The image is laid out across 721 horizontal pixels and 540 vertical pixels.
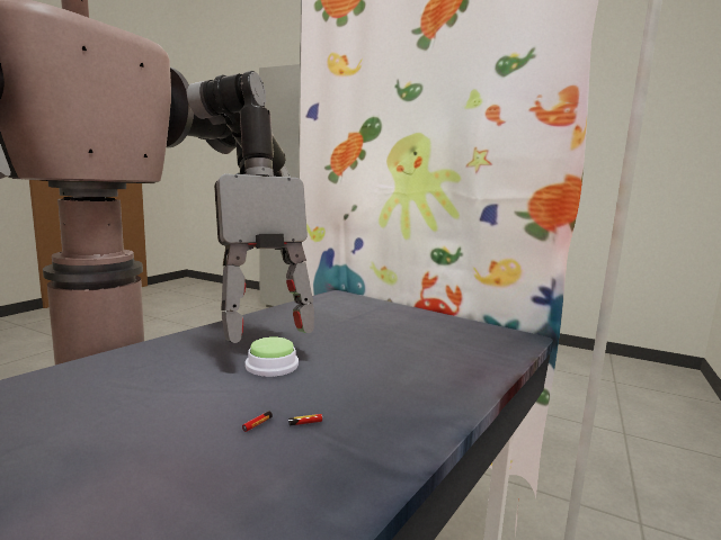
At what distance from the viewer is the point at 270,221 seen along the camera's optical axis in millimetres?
731

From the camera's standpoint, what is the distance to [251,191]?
71.8cm

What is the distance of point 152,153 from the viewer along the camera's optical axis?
2.711 feet

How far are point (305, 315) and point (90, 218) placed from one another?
0.427 meters

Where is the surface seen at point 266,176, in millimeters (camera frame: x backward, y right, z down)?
(-733, -158, -158)

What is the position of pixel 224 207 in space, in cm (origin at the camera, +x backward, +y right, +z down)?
(-69.6, -21.6, -9.9)

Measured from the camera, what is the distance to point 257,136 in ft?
2.375

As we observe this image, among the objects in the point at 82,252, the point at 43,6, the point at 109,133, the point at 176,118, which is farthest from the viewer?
the point at 176,118

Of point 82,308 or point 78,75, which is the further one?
point 82,308

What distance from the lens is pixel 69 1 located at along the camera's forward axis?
73.8 cm

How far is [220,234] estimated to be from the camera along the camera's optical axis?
0.707 m

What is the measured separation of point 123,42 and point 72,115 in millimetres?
161

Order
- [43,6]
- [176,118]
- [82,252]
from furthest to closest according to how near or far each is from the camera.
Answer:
[176,118], [82,252], [43,6]

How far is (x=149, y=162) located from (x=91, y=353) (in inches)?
14.55

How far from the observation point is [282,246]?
0.714 meters

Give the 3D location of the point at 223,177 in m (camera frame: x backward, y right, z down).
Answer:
(-0.698, -0.218, -0.148)

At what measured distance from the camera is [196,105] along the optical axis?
75.3cm

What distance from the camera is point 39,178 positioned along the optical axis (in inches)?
27.43

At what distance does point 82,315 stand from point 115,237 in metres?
0.152

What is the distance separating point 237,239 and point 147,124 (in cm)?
31.0

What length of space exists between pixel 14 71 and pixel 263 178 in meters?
0.379

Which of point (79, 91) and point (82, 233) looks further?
point (82, 233)

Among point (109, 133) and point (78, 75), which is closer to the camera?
point (78, 75)
